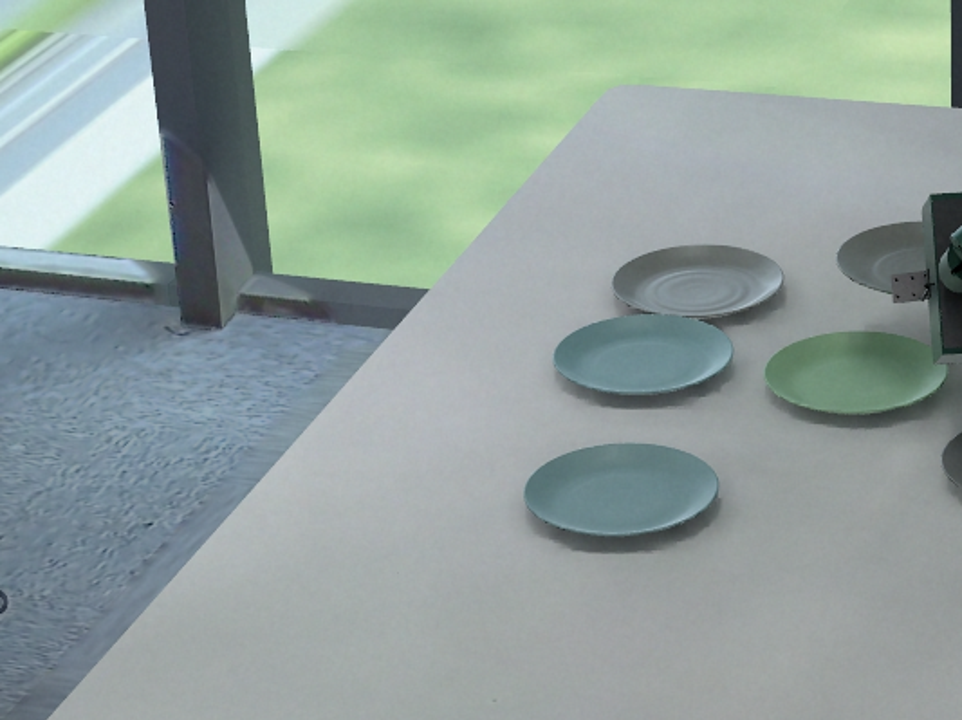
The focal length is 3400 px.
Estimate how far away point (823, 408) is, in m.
3.303
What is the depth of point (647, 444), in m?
3.256
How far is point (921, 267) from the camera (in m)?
3.391
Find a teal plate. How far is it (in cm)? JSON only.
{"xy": [672, 356], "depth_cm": 345.8}
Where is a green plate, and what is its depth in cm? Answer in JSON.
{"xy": [851, 381], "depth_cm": 338.6}
